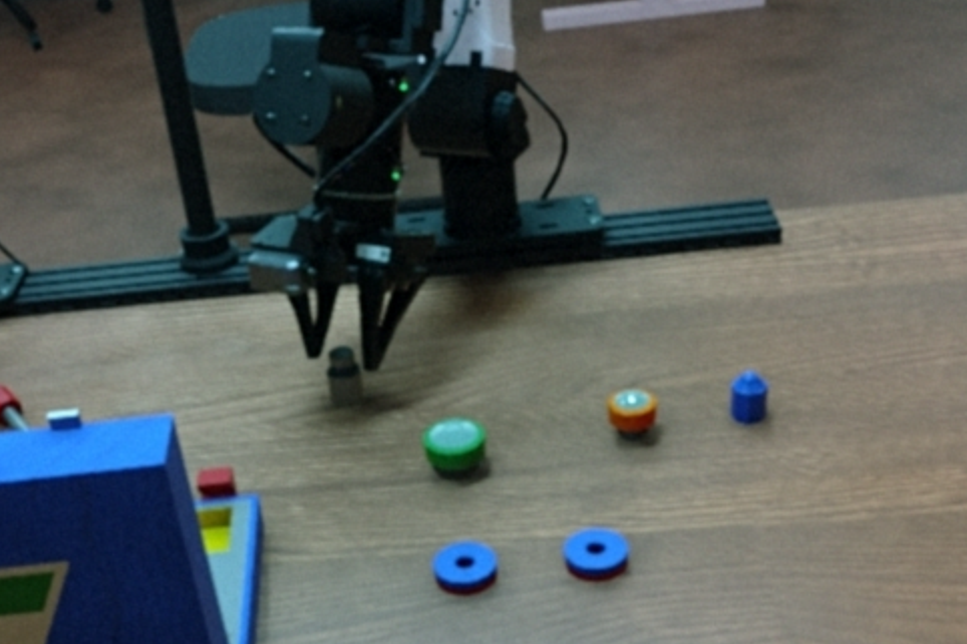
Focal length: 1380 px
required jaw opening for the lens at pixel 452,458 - 1.5 inches
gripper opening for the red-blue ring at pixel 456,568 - 1.5 inches
